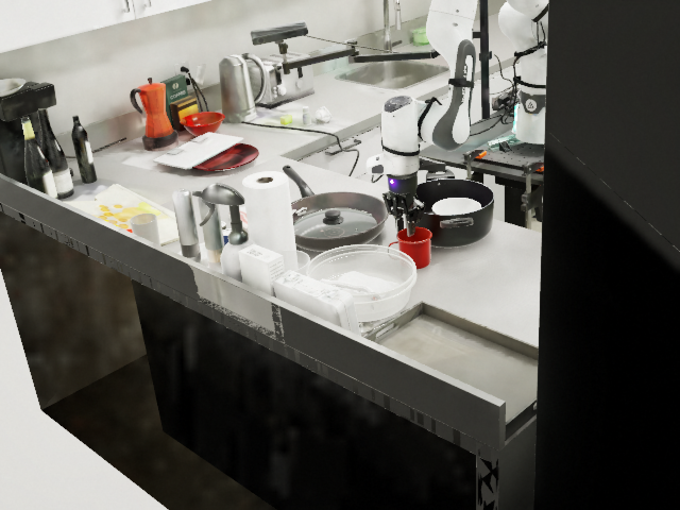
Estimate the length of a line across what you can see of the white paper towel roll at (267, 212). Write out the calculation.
Physical size ≈ 10.9 cm
Endpoints: (246, 215), (291, 210)
Size in the image = √((291 − 246)² + (215 − 210)²) = 45 px
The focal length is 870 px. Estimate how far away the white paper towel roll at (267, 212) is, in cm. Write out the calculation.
Distance from the camera = focal length × physical size / size in the image = 870 × 10.9 / 45 = 210.7 cm
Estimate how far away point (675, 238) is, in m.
1.157
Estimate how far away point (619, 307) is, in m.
1.265
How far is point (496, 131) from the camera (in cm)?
274.7
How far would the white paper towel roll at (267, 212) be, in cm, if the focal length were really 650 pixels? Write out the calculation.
Distance from the camera = focal length × physical size / size in the image = 650 × 10.9 / 45 = 157.4 cm
